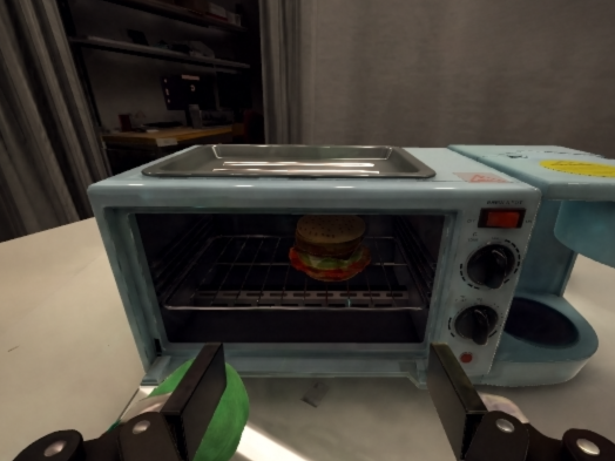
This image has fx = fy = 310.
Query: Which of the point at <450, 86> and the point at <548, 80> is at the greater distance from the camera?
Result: The point at <450, 86>
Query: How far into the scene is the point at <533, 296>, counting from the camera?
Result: 352 millimetres
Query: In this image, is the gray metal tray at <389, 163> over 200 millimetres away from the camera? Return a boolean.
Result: True
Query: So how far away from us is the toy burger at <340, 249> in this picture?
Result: 286 millimetres
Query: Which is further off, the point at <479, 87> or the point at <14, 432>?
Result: The point at <479, 87>
